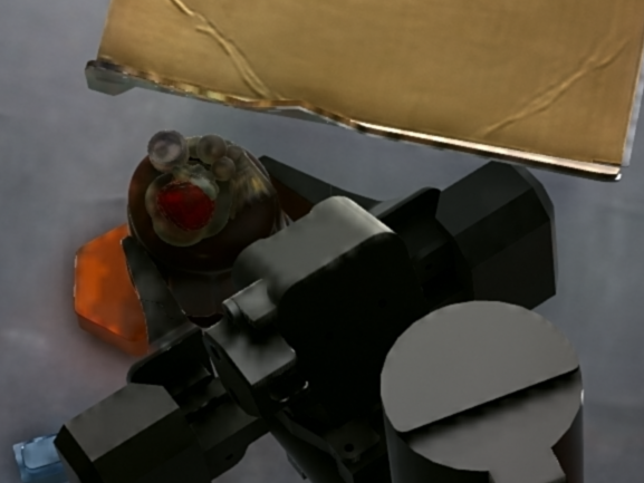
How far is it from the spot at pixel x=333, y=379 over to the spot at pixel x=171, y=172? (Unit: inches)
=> 4.8
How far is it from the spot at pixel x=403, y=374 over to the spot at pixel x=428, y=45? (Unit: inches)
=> 5.9
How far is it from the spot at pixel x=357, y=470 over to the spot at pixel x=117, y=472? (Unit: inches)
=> 3.1
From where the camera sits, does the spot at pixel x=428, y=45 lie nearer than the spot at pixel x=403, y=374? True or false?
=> False.
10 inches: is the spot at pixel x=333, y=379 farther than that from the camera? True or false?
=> True.
